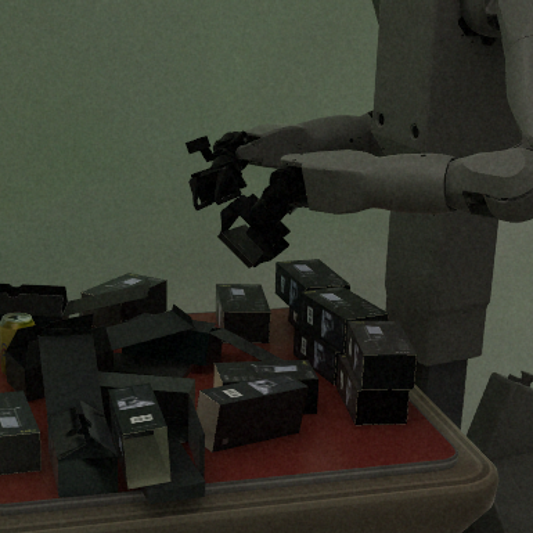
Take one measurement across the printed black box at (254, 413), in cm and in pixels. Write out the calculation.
Real size ≈ 10.9 cm
Edge pixels: (248, 380), (260, 441)
Apparent size = √((260 − 248)² + (441 − 380)²) = 62 px
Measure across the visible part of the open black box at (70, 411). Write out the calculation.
Real size ≈ 9.4 cm
Edge pixels: (47, 414), (103, 409)
Apparent size = √((103 − 47)² + (414 − 409)²) = 56 px
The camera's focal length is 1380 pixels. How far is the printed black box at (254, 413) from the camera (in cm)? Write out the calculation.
Depth = focal length × real size ÷ apparent size = 1380 × 10.9 ÷ 62 = 242.6 cm
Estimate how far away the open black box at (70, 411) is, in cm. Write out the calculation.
Depth = focal length × real size ÷ apparent size = 1380 × 9.4 ÷ 56 = 231.6 cm
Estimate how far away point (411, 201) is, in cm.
239.3
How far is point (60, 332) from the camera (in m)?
2.410
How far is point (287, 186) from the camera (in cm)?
249.2
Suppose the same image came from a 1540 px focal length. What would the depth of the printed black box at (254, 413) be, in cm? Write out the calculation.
Depth = focal length × real size ÷ apparent size = 1540 × 10.9 ÷ 62 = 270.7 cm
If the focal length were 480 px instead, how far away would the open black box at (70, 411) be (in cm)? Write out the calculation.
Depth = focal length × real size ÷ apparent size = 480 × 9.4 ÷ 56 = 80.6 cm
